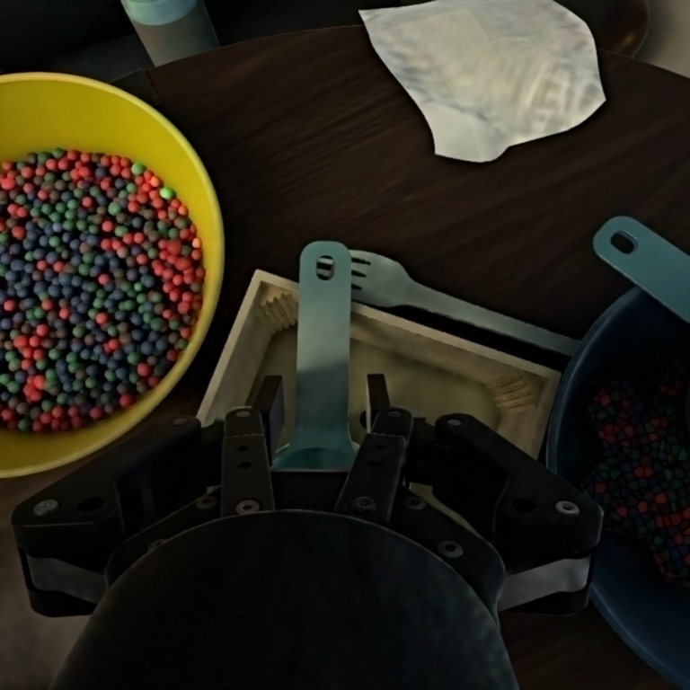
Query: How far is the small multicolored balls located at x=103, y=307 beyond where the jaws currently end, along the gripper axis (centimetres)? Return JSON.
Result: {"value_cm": 4.7}
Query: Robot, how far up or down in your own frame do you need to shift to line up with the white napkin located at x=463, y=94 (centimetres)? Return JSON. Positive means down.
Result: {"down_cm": -13.1}
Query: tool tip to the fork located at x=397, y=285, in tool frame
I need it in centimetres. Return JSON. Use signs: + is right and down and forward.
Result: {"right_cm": 3.5, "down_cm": -3.4, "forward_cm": 6.4}
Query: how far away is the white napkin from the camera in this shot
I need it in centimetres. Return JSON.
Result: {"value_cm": 29.1}
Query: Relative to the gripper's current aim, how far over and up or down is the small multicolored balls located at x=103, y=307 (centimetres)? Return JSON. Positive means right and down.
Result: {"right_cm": -10.9, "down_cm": -2.7}
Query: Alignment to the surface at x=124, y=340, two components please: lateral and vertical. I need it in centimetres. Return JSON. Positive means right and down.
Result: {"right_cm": -9.4, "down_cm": -1.5}
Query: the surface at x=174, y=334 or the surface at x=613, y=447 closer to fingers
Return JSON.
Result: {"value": "surface at x=174, y=334"}
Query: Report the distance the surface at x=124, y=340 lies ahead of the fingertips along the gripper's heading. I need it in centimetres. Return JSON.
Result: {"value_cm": 3.2}
